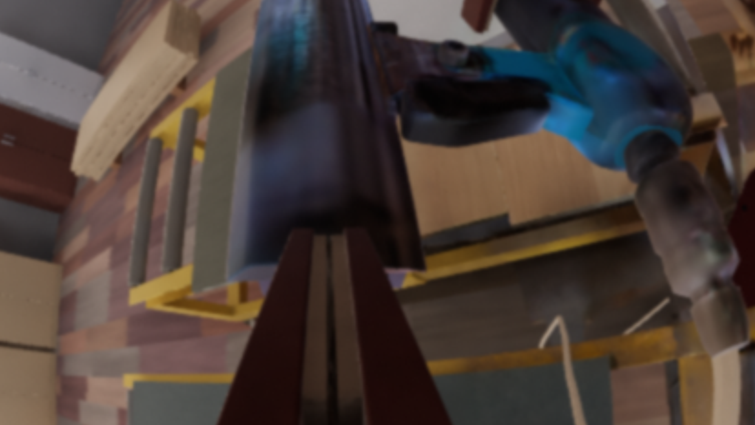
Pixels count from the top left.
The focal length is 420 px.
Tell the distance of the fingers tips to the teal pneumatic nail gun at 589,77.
From the end effector fingertips to the teal pneumatic nail gun it is 9.5cm.
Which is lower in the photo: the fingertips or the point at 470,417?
In the photo, the point at 470,417 appears lower than the fingertips.
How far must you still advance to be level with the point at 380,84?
Along the tool axis, the point at 380,84 sits beyond the tool tip by 4.6cm.
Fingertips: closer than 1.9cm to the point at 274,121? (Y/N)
N.
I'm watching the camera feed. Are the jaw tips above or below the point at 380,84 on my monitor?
The jaw tips appear below the point at 380,84 in the picture.
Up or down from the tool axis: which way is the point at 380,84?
In the gripper's frame, the vertical direction toward the point at 380,84 is up.
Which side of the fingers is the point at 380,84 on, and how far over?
The left/right displacement of the point at 380,84 relative to the tool tip is 1.3cm to the right.
